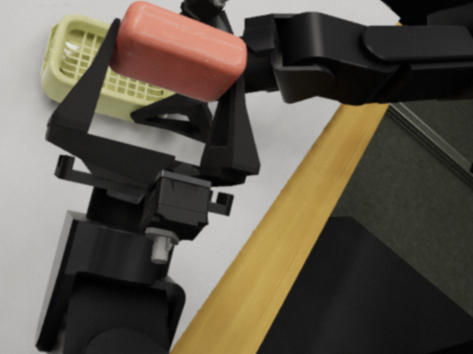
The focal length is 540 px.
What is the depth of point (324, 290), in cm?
105.7
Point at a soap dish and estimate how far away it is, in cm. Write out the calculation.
Position in the image: (77, 26)
Edges: (48, 96), (88, 17)
Size in the image = √((88 - 48)² + (96 - 17)²) = 89 px
True size ≈ 9.0 cm
Distance from the camera = focal length × true size / size in the image = 540 × 9.0 / 89 = 54.6 cm
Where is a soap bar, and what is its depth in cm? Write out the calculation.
Position in the image: (178, 65)
Edges: (117, 33), (241, 74)
Size in the image = √((241 - 117)² + (74 - 33)²) = 131 px
True size ≈ 7.7 cm
Distance from the camera = focal length × true size / size in the image = 540 × 7.7 / 131 = 31.7 cm
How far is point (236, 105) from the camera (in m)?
0.35
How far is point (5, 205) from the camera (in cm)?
46.9
